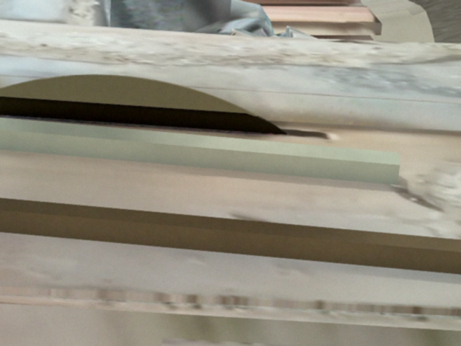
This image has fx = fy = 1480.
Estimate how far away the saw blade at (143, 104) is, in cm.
70.8
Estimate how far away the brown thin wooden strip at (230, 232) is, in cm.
60.9
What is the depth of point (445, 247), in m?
0.57
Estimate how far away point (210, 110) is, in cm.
68.6
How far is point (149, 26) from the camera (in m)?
0.82
